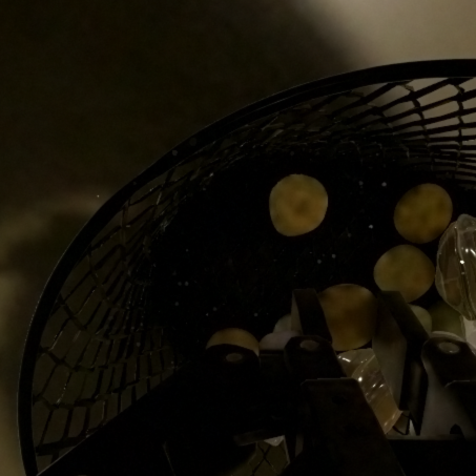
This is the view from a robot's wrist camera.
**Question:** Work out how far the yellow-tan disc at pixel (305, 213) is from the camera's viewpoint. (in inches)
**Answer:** Approx. 8.2 in.

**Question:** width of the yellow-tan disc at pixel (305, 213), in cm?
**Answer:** Approx. 2.3 cm.

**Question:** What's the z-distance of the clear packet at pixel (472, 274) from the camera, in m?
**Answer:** Approx. 0.203 m.

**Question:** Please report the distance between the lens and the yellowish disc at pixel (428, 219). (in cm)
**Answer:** Approx. 21.1 cm.

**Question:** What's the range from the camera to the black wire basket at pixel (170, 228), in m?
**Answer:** Approx. 0.215 m.

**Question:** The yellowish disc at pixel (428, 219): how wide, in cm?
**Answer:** Approx. 2.4 cm.

